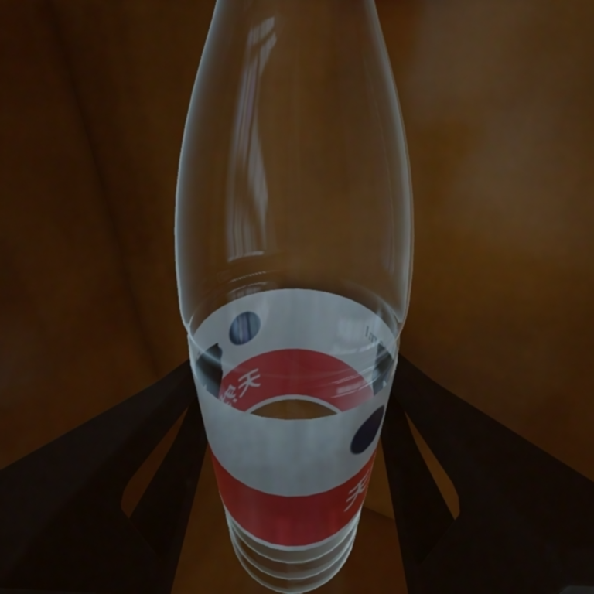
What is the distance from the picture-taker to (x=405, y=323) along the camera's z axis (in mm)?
115

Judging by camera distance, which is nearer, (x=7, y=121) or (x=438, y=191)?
(x=438, y=191)

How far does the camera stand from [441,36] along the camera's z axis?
76 millimetres

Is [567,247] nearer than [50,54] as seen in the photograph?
Yes

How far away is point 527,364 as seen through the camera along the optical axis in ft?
0.34

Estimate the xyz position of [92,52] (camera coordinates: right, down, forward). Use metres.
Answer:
(-0.086, -0.102, 0.119)

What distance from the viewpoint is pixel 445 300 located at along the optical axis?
0.10m

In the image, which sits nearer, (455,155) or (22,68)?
(455,155)

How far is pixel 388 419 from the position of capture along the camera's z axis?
94 mm

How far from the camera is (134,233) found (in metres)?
0.15

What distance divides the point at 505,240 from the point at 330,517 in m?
0.10

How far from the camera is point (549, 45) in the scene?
7.0cm

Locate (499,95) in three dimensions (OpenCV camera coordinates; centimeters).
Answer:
(5.5, -5.5, 7.7)

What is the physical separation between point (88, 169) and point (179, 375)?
127mm

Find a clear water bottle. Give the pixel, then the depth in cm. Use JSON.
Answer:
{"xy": [284, 275], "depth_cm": 4.9}

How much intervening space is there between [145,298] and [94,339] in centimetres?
3.5

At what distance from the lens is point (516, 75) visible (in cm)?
7.4
